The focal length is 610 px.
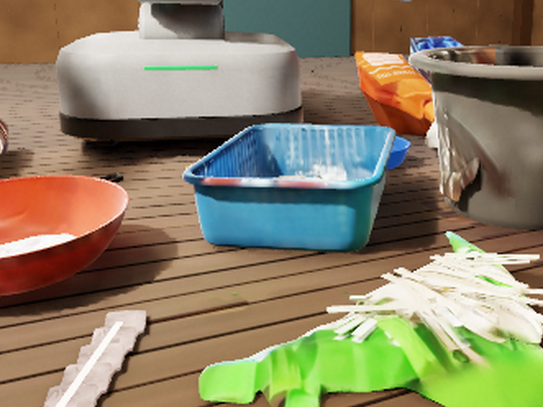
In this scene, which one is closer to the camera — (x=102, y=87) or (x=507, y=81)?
(x=507, y=81)

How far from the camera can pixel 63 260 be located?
0.842 meters

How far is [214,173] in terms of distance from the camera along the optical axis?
1.062m

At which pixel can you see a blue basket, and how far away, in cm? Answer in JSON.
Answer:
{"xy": [292, 214], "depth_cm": 93.1}

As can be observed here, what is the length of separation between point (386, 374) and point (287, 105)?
0.997m

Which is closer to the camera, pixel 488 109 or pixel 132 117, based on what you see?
pixel 488 109

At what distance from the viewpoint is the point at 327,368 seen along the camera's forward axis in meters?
0.644

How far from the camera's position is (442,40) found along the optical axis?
154.1 centimetres

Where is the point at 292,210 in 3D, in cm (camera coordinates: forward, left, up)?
(92.9, -3.5, -1.1)

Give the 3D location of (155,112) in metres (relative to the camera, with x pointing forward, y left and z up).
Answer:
(1.474, 0.259, 0.213)

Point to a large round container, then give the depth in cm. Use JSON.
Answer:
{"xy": [504, 158], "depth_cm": 94.9}

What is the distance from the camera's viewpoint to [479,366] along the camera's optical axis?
2.018 ft

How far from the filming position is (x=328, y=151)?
126.4cm

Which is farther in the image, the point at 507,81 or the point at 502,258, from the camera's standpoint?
the point at 507,81

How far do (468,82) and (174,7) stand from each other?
2.843ft

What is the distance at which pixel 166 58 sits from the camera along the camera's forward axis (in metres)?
1.443

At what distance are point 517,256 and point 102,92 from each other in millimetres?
1015

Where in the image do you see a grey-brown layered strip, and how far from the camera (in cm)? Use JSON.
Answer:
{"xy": [86, 383], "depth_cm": 67.8}

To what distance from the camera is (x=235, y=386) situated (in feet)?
2.105

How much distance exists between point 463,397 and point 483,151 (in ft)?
1.641

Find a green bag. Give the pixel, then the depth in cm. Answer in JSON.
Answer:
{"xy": [506, 384], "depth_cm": 58.9}
